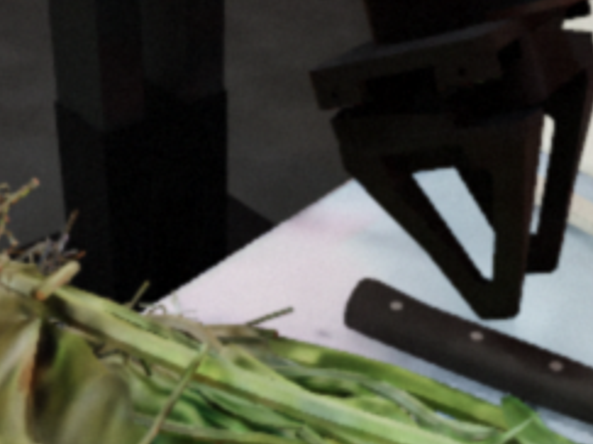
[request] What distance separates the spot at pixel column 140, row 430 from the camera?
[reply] 308 mm
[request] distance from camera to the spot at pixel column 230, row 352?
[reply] 396 mm
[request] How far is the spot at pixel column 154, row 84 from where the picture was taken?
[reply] 1140 mm
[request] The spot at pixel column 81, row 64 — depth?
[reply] 1042 mm
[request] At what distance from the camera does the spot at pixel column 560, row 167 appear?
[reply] 410 mm
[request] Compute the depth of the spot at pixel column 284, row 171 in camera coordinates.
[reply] 2169 mm
